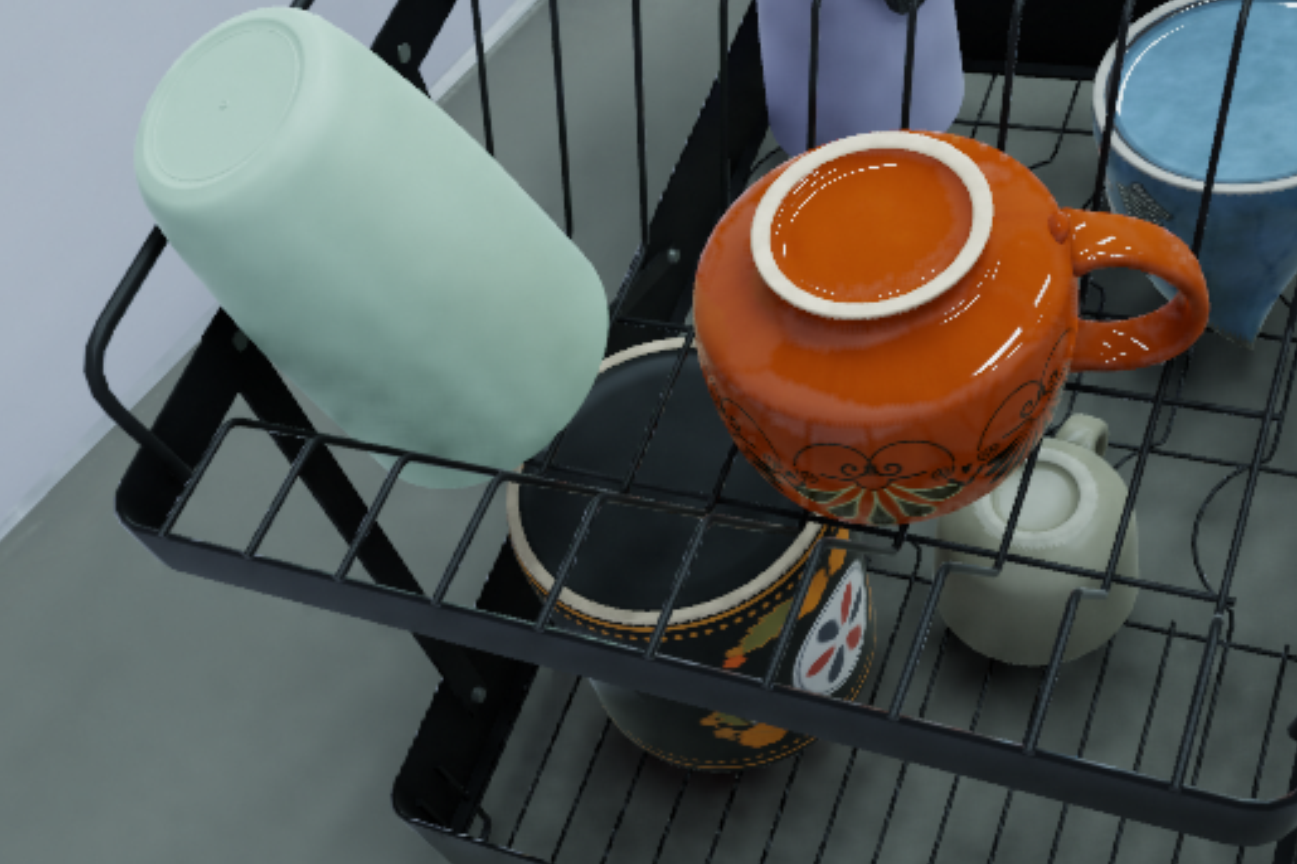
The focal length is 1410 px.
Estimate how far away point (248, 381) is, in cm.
34.9
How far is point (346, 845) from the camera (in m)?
0.548
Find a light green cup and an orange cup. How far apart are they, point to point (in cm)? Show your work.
Light green cup: pixel (278, 217), depth ~ 28.8 cm
Orange cup: pixel (925, 253), depth ~ 28.5 cm
Offset in the image plane ~ 13.2 cm
Depth offset = 28.8 - 28.5 = 0.3 cm
Total distance = sqrt(offset in the image plane**2 + depth offset**2) = sqrt(13.2**2 + 0.3**2) = 13.2 cm
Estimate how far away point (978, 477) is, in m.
0.305
